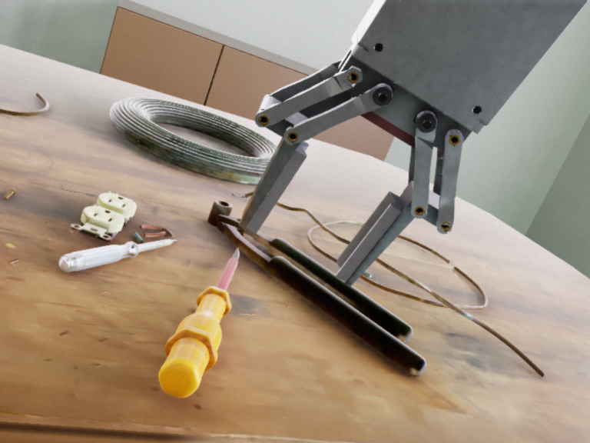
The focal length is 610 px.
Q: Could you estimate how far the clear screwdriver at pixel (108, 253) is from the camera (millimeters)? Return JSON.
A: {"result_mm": 471}
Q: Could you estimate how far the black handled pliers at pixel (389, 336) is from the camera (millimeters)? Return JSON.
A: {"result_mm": 501}
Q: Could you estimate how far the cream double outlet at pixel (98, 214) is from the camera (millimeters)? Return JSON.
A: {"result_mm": 512}
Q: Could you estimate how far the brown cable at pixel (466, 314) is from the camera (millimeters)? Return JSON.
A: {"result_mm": 576}
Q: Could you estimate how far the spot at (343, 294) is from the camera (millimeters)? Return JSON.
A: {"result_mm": 560}
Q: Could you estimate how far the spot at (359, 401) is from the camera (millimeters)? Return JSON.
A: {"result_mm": 428}
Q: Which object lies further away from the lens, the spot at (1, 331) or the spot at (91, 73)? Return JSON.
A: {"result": "spot at (91, 73)"}
